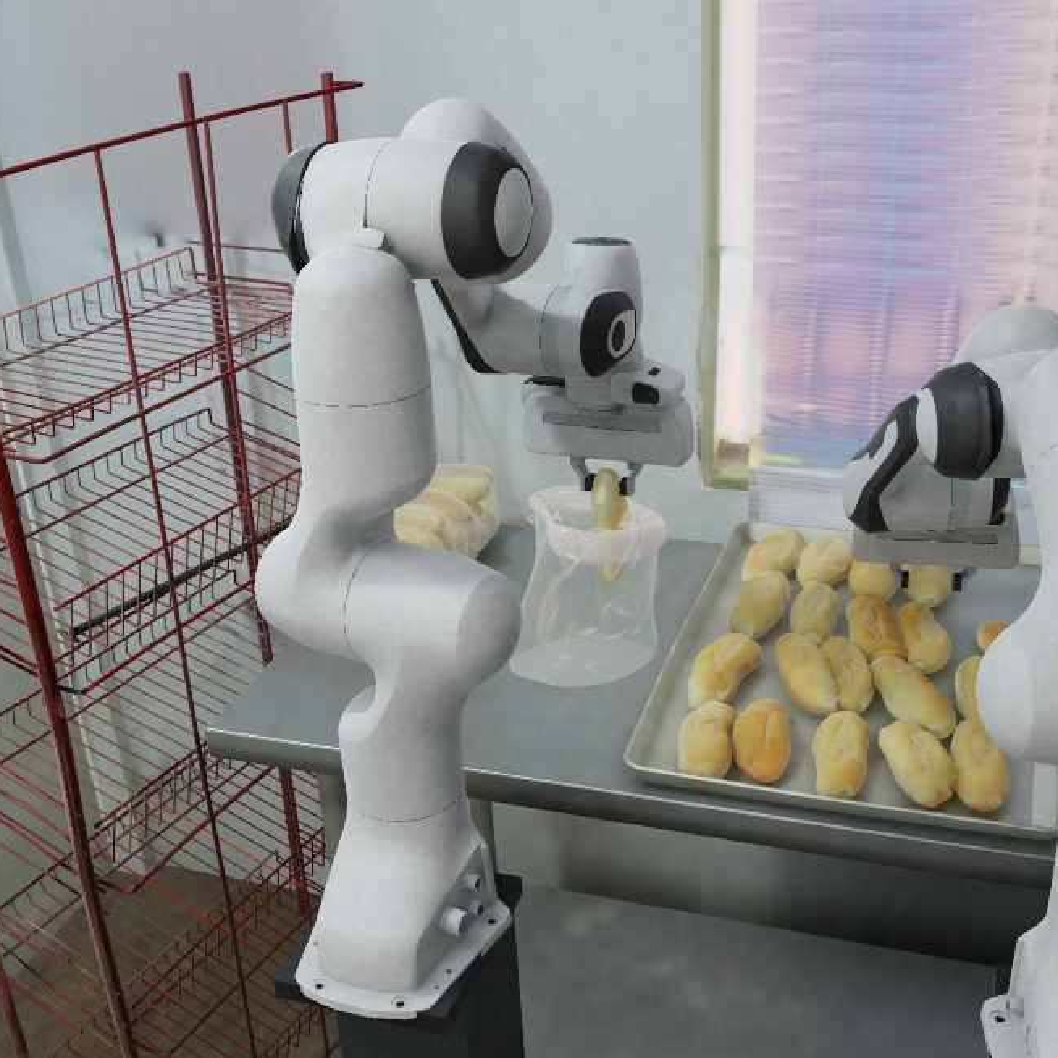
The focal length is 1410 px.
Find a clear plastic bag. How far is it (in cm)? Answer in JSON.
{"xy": [608, 617], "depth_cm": 169.7}
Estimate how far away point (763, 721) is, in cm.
156.0
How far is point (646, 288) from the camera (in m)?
2.036
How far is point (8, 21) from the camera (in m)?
2.211
